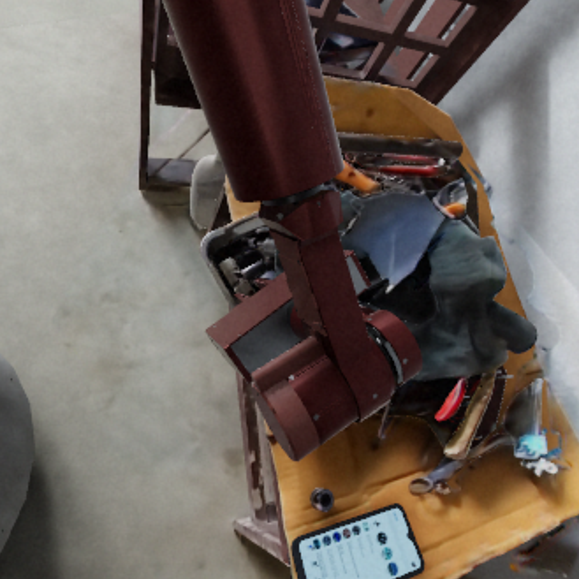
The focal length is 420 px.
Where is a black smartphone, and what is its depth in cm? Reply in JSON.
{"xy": [375, 553], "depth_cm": 50.8}
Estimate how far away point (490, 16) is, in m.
0.772
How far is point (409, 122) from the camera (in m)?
0.834
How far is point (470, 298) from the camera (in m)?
0.614
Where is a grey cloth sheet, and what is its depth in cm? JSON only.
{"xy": [400, 240], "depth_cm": 60.7}
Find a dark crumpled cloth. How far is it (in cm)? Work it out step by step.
Pixel: (481, 271)
Edges: (456, 220), (474, 376)
Span in pixels = sqrt((474 - 456)^2 + (376 - 220)^2) = 157 px
Real span ≈ 25.2 cm
Distance from the camera = focal length * real span / span in pixels = 420 * 25.2 / 157 = 67.4 cm
